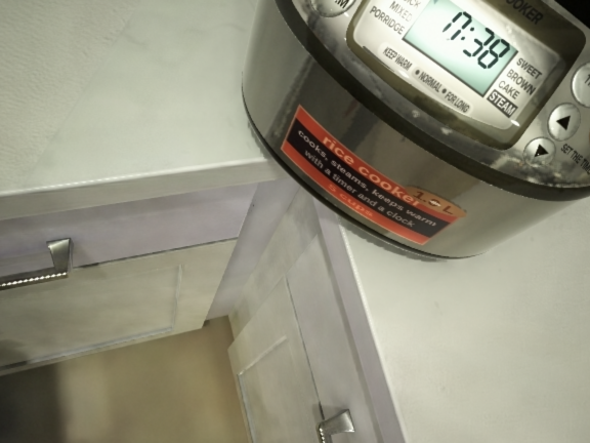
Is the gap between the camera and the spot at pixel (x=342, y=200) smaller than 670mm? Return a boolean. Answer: True
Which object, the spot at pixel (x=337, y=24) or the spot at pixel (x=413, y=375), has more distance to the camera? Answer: The spot at pixel (x=413, y=375) is further away.
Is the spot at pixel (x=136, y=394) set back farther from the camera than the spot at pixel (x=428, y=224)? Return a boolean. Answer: True
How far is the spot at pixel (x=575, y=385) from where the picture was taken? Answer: I'd say 362mm.
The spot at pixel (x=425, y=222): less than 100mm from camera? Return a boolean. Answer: False
